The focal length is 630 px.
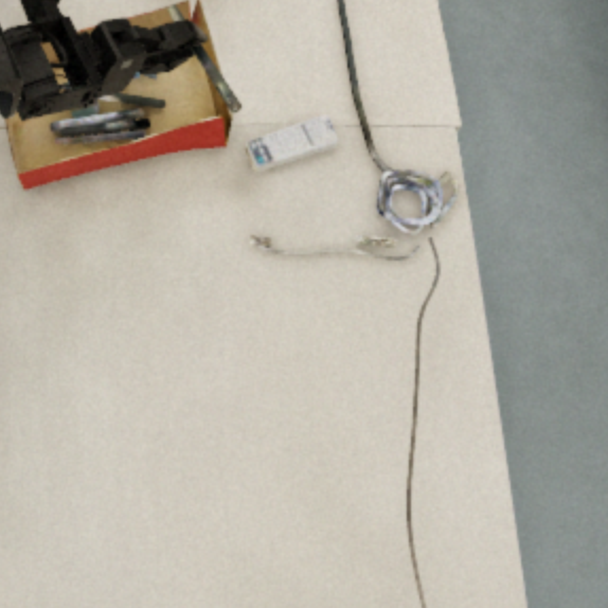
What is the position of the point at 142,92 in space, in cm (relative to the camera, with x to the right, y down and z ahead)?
(-26.6, -32.6, 94.1)

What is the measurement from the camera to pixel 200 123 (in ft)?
2.891

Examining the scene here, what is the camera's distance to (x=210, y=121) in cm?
88.2

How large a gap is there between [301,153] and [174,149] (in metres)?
0.195

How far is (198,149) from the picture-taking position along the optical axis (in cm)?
93.2

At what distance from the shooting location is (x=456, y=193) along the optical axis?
0.954 metres

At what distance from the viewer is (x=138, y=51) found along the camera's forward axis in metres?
0.644

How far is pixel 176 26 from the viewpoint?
69.6cm

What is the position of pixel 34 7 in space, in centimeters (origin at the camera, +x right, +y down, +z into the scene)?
(-32.1, -31.5, 61.4)

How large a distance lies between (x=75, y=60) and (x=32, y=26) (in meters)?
0.065

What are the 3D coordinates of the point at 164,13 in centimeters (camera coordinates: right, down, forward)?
(-24.1, -45.3, 91.8)

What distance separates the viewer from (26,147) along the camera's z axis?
898 millimetres

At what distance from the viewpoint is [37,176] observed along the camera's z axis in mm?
854

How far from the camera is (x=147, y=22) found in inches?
36.42
